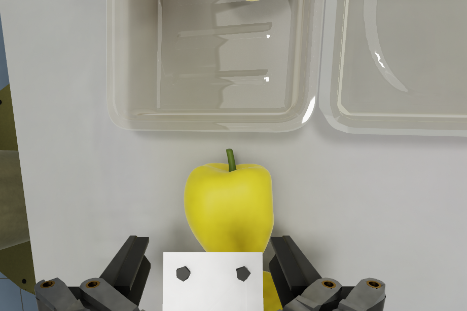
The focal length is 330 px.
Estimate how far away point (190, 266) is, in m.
0.089
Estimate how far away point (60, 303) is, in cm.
13.3
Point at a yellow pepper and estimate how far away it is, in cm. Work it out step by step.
Position in the image: (221, 196)
Endpoints: (184, 199), (272, 201)
Size in the image = √((272 - 184)² + (201 - 199)²) = 88 px
Actual size ≈ 6.6 cm
Distance from the camera = focal length · actual size / size in the image = 330 · 6.6 / 88 = 24.8 cm
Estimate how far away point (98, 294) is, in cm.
13.7
